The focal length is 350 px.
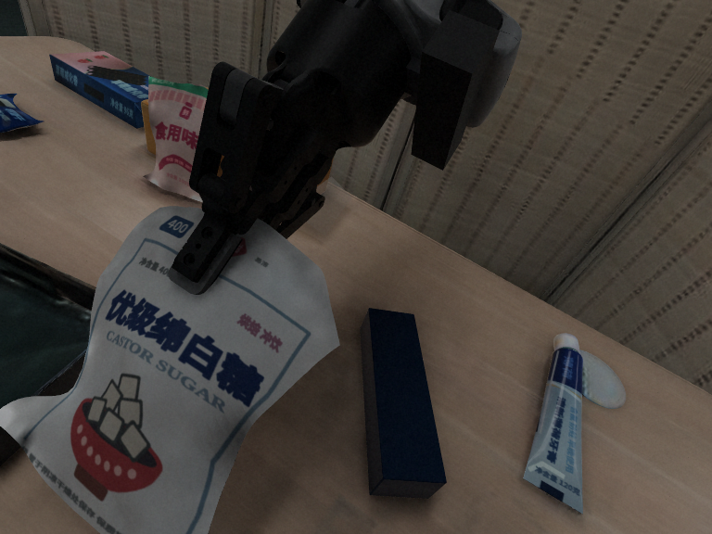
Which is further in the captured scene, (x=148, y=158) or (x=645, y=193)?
(x=645, y=193)

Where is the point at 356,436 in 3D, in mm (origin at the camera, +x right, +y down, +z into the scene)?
(0, 146, 306)

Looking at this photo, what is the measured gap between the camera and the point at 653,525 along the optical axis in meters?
0.315

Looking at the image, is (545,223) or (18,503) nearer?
(18,503)

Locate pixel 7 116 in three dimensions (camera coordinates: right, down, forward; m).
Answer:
(-0.468, -0.202, 0.476)

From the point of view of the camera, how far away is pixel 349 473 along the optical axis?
11.17 inches

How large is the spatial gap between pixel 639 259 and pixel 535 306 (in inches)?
14.90

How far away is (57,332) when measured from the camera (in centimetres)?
30.1

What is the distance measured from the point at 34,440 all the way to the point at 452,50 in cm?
28.4

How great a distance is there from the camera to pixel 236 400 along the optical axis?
0.179 metres

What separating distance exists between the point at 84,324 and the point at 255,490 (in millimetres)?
207

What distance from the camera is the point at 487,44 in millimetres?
156

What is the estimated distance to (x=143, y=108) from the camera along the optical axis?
493 mm

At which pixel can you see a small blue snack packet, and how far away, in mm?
(9, 118), 477 mm

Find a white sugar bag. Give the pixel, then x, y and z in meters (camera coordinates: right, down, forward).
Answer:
(185, 391), at (-0.083, 0.061, 0.173)

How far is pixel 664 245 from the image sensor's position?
0.660m

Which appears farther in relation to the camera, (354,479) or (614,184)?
(614,184)

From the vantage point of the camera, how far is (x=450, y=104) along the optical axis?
7.06 inches

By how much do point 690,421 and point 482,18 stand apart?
51.0 cm

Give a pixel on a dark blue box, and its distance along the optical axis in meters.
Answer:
(387,390), 0.308 meters
